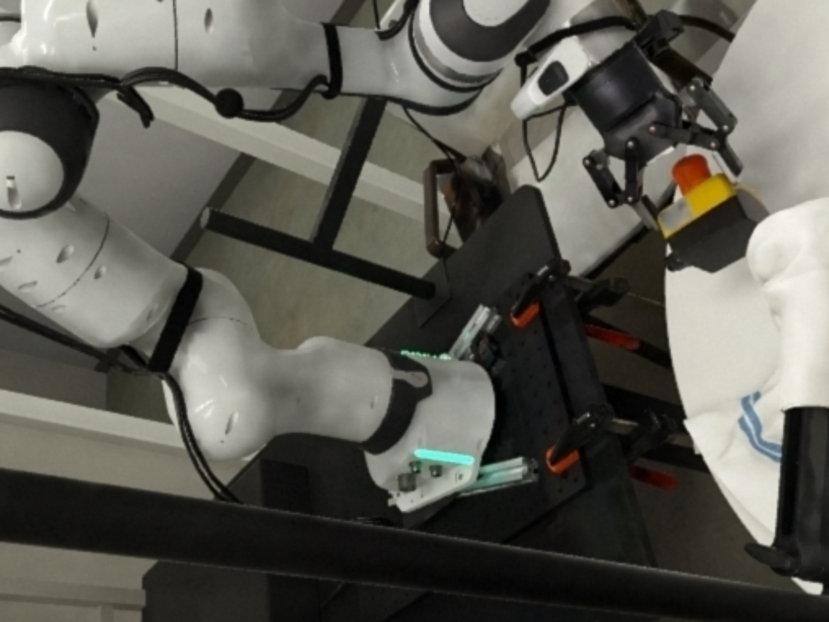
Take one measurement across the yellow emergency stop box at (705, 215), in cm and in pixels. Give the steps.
Physical size ≈ 10.9 cm
Edge pixels: (672, 272), (727, 179)
Size in pixels = √((727 − 672)² + (272 − 179)²) = 108 px
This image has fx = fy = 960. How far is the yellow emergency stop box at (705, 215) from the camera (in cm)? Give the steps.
Distance from the camera = focal length × physical size / size in pixels = 960 × 10.9 / 108 = 96.9 cm
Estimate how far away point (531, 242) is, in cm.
122.5
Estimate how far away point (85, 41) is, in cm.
72.2
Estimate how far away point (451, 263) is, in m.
1.363
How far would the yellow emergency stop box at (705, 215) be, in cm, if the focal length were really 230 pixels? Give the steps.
Distance from the camera = focal length × physical size / size in pixels = 230 × 10.9 / 108 = 23.2 cm
